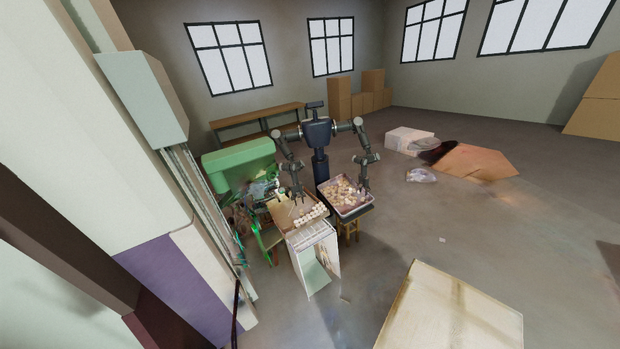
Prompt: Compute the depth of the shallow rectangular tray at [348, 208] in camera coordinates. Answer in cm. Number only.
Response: 155

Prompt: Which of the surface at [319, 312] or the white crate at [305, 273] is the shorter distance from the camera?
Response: surface at [319, 312]

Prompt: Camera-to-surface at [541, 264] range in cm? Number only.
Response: 149

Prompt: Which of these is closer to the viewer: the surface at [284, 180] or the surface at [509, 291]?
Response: surface at [509, 291]

